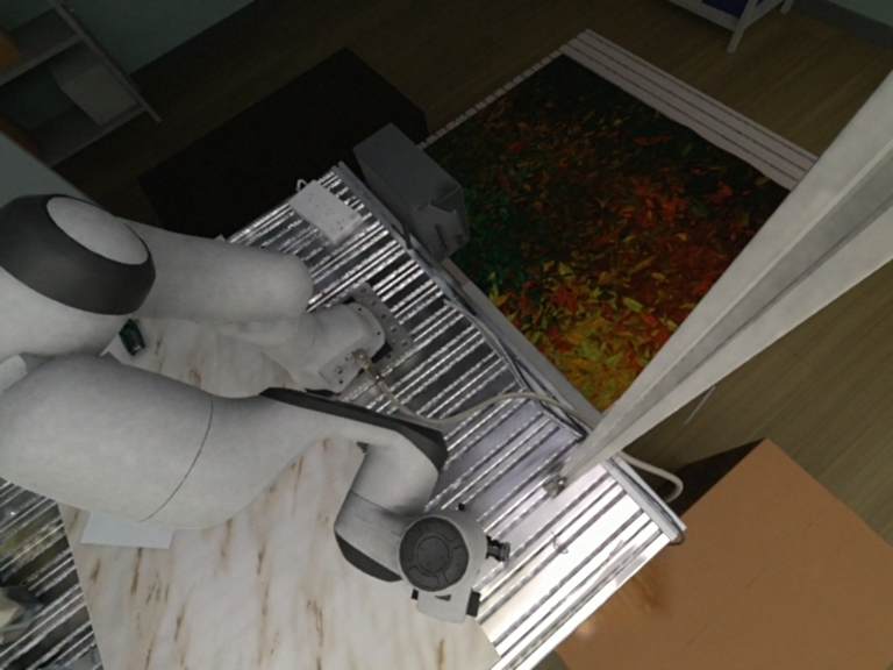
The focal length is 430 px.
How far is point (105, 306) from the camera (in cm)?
31.3
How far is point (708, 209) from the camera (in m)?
1.101
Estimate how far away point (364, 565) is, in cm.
48.1
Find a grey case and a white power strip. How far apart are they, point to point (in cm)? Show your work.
Grey case: at (415, 199), depth ~ 99.3 cm
White power strip: at (315, 212), depth ~ 113.7 cm
Gap across the image ~ 27.5 cm
Depth gap = 113.7 - 99.3 = 14.4 cm
Total distance = sqrt(gap across the image**2 + depth gap**2) = sqrt(27.5**2 + 14.4**2) = 31.0 cm
